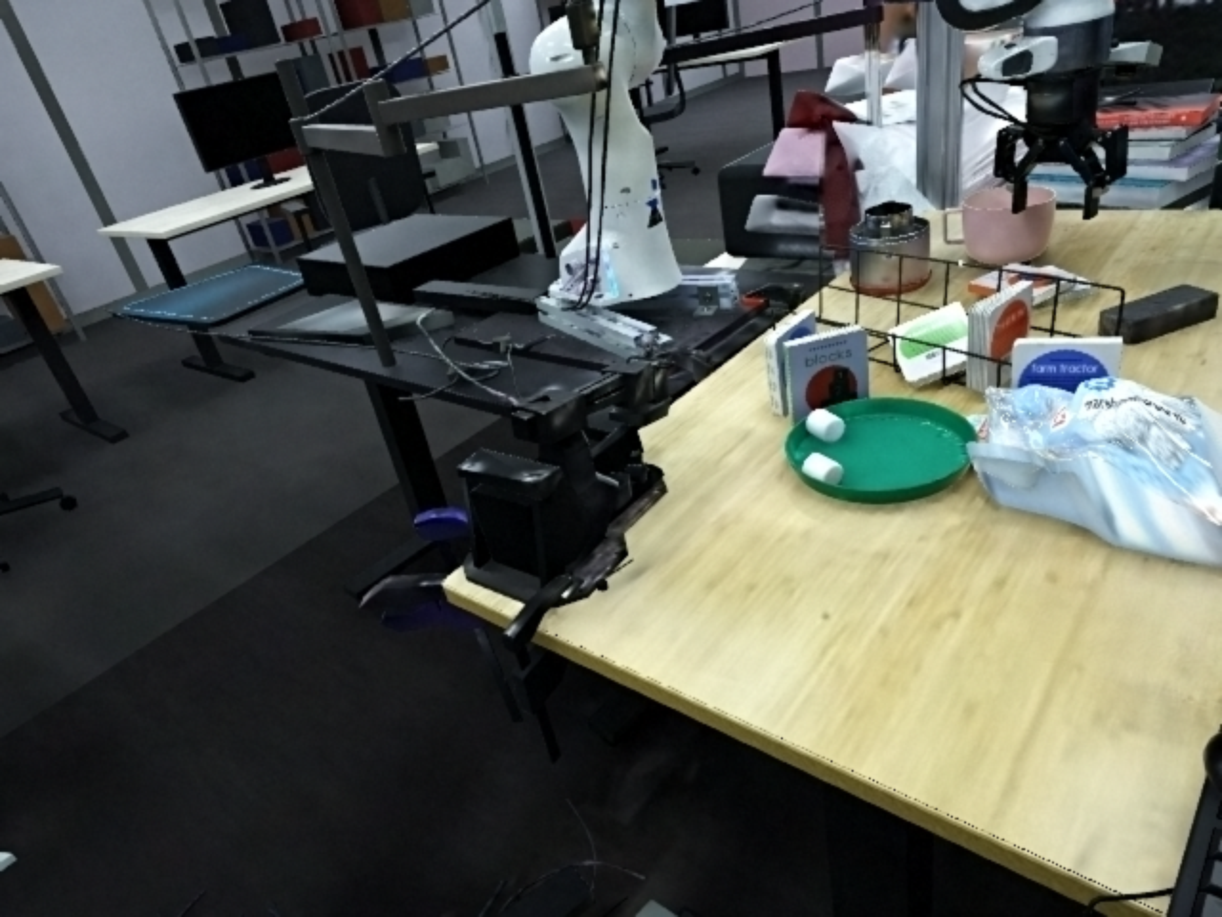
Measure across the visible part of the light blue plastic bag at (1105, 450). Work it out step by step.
Actual span: about 12.8 cm
Endpoints: (1088, 529), (1122, 380)
Span in pixels = sqrt((1122 - 1088)^2 + (529 - 380)^2) = 153 px
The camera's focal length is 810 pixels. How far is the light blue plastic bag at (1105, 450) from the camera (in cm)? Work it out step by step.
Distance = focal length * actual span / span in pixels = 810 * 12.8 / 153 = 67.8 cm
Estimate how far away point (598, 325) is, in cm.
121.8
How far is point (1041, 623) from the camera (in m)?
0.60
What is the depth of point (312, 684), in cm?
184.1
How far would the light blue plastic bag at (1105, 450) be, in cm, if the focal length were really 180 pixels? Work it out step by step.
Distance = focal length * actual span / span in pixels = 180 * 12.8 / 153 = 15.1 cm
